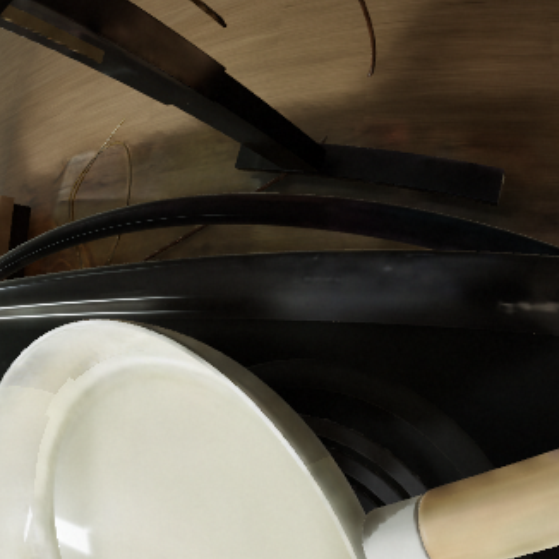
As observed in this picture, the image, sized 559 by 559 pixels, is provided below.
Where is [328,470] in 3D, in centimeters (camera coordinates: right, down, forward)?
(1.7, 6.8, 16.9)

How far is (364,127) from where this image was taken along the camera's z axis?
124.0cm

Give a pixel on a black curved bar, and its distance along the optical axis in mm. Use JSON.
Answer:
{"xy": [110, 223], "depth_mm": 413}

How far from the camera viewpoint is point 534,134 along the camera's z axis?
1.032 m

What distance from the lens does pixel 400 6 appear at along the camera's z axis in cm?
124.5

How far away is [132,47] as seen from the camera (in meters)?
0.631

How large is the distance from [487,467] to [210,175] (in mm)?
1363

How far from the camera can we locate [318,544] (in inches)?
8.03

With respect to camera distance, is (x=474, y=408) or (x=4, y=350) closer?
(x=474, y=408)

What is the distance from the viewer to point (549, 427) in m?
0.178

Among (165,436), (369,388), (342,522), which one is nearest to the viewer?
(342,522)

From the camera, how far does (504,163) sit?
1057mm

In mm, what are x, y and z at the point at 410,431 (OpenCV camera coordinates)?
(58, 67, 210)

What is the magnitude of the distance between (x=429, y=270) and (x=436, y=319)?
0.073 feet

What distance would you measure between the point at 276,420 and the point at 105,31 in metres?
0.608

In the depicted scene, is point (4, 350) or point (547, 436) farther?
point (4, 350)

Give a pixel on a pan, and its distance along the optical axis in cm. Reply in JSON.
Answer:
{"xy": [150, 527], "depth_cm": 25.5}

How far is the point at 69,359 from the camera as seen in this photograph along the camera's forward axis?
0.888 ft

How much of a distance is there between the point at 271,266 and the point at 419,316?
74 mm
